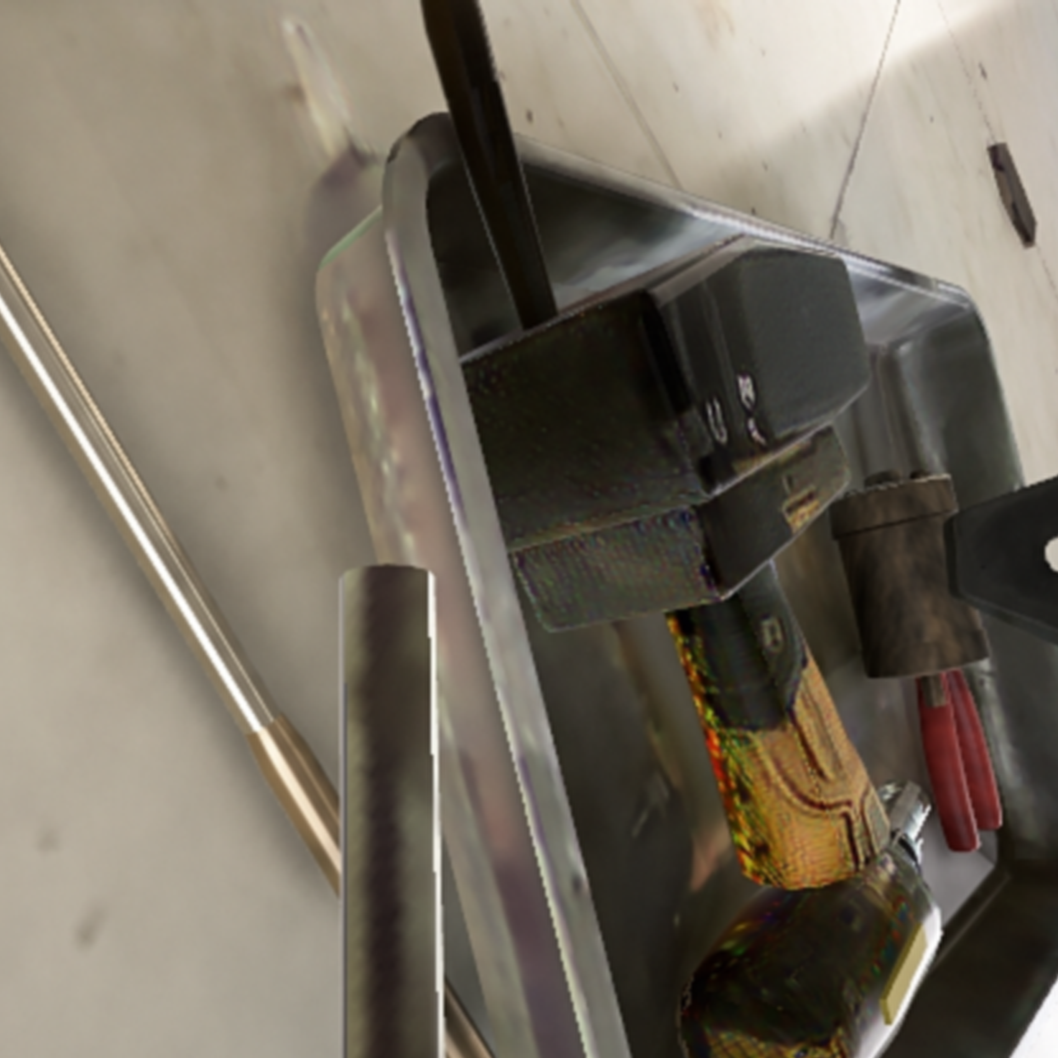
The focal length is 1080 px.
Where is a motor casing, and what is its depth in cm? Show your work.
Location: (906, 539)
Edge pixels: (883, 472), (936, 705)
Size in pixels = √((936 - 883)² + (705 - 472)²) = 239 px
Actual size ≈ 10.7 cm
Distance = focal length × actual size / size in pixels = 1080 × 10.7 / 239 = 48.4 cm
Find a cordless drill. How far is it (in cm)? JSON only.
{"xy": [592, 483], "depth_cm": 26.4}
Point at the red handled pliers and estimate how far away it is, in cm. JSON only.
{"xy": [964, 799], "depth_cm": 52.2}
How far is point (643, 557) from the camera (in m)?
0.273
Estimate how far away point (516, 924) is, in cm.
25.6
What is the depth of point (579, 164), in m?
0.295
